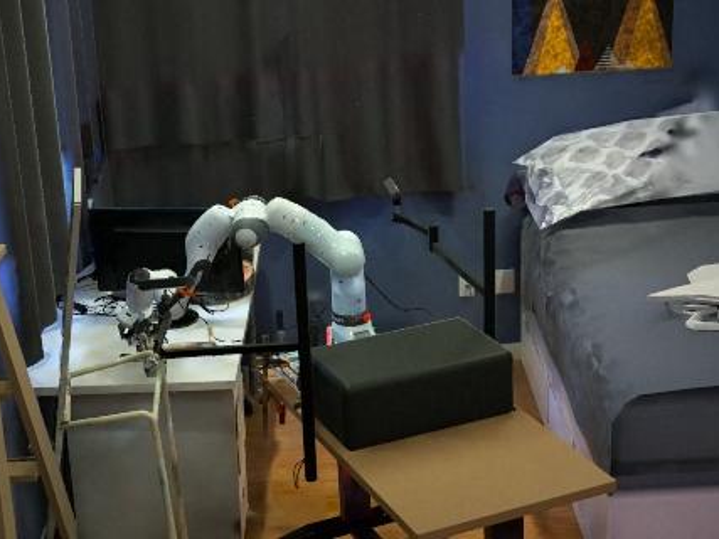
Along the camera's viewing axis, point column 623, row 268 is 5.46 meters out.
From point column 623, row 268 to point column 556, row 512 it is 0.99 meters.
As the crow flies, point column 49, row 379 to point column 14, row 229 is 0.63 meters.
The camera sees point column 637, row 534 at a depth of 4.58 meters.
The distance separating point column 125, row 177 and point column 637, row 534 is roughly 2.67 meters.
